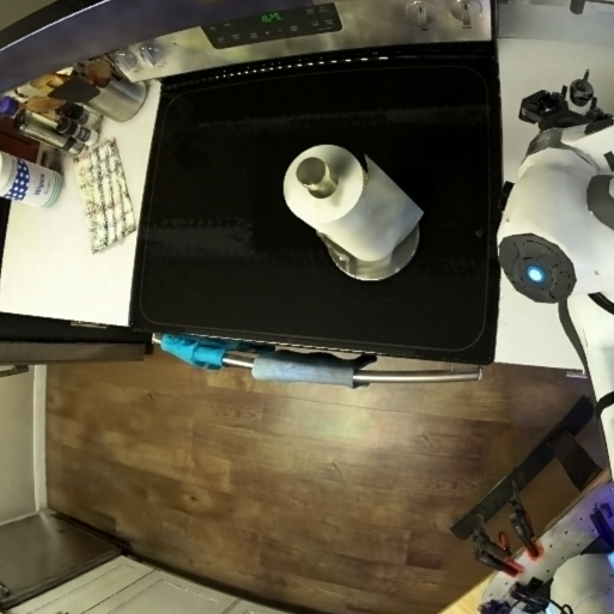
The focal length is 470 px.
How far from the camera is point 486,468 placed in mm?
1560

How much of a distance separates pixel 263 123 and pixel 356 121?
19.5 cm

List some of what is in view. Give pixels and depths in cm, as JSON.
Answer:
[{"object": "paper towel holder", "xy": [396, 265], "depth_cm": 80.1}, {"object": "paper towel roll", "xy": [360, 224], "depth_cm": 60.2}]

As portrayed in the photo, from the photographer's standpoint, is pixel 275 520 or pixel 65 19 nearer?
pixel 65 19

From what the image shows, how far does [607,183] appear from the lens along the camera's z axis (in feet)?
1.087

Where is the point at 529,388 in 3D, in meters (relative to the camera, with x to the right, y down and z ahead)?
(0.791, 0.283, 1.535)

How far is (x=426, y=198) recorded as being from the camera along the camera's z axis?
0.806 m

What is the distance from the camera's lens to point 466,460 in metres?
1.588

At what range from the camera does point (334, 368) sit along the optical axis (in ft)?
2.993

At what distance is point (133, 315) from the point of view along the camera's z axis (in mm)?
1000

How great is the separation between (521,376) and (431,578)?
85.3 cm

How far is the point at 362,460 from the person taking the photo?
171.7 centimetres

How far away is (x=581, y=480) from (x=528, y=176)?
879 millimetres

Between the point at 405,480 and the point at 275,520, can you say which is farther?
the point at 275,520

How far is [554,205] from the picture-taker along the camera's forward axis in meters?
0.337

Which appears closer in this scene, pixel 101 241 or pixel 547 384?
pixel 101 241

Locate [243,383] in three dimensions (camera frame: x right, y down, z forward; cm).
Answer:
(-25.9, 31.2, 190.3)

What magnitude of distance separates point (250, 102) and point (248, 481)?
1.491 m
